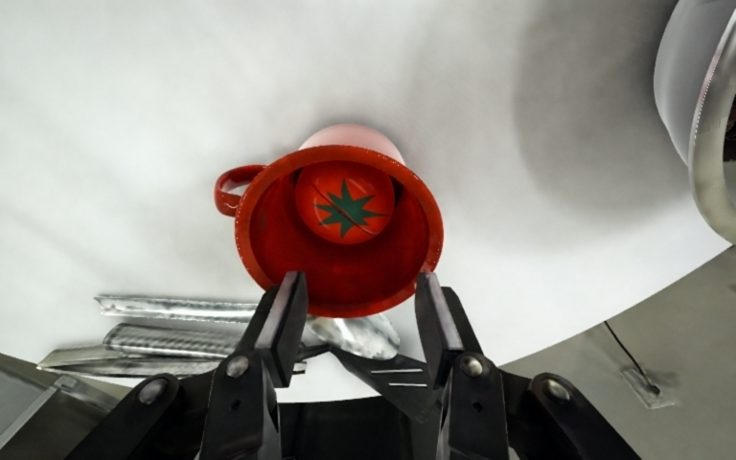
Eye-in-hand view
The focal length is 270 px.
how much do i slide the jaws over and up or down so they're lined up on point (257, 115)
a) left: 6.6 centimetres; up: 5.5 centimetres
b) right: 6.6 centimetres; up: 5.5 centimetres
c) right: 6.6 centimetres; down: 5.5 centimetres
d) left: 6.6 centimetres; down: 5.5 centimetres
a
Camera view: point (1, 51) left or right of the gripper?
a) right
b) left
b
I need the approach-axis distance from the fingertips to point (257, 115).
a) 17.7 centimetres
b) 2.4 centimetres
c) 4.7 centimetres
d) 9.1 centimetres
d
Is point (569, 167) on the left or right of the gripper as seen in the photo?
a) left
b) right
b
How much more forward travel do the fingers need to be level with point (569, 167)?
a) 9.1 centimetres
b) 16.8 centimetres
a
